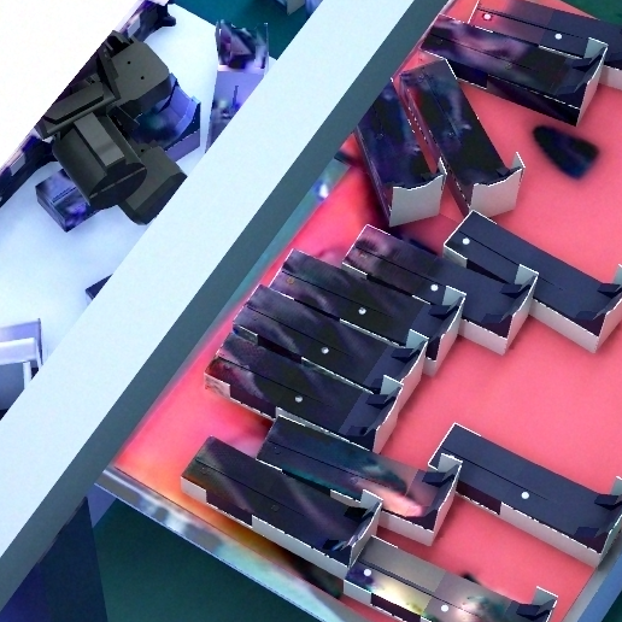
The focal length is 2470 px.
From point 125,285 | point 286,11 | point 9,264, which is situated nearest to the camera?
point 125,285

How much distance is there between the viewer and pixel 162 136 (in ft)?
7.422

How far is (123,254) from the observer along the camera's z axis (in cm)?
223.2

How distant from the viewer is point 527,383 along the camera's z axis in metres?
2.035

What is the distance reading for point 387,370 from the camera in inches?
78.85

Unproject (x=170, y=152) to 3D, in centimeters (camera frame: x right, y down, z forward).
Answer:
(-12.9, -14.6, 226.7)

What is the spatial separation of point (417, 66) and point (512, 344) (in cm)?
28.0

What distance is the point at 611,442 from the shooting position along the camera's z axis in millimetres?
2006

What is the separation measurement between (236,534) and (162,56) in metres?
0.578

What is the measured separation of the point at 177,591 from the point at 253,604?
0.212 feet

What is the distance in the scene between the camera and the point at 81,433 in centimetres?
79.5

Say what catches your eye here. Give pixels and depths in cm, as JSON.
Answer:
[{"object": "rectangular component", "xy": [468, 617], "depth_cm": 189.1}]

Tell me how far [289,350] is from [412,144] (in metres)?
0.230

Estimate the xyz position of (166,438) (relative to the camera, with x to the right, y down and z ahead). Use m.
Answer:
(-0.117, 0.103, 2.008)

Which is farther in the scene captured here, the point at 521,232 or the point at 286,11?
the point at 286,11

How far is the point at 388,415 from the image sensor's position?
1.956m

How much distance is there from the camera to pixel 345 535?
75.75 inches

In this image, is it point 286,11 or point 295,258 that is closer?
point 295,258
